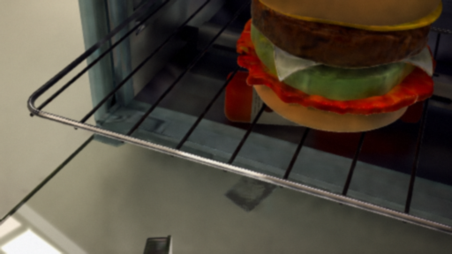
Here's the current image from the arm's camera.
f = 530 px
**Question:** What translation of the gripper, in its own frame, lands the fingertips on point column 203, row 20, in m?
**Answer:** Move 0.033 m left, 0.063 m up and 0.228 m forward.

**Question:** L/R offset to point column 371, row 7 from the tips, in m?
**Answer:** Best guess: 0.020 m right.

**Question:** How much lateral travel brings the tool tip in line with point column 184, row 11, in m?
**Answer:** I'd say 0.045 m left.

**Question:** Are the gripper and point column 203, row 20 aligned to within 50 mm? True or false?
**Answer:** False

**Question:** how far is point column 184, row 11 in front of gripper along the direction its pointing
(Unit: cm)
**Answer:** Around 19.4 cm forward.

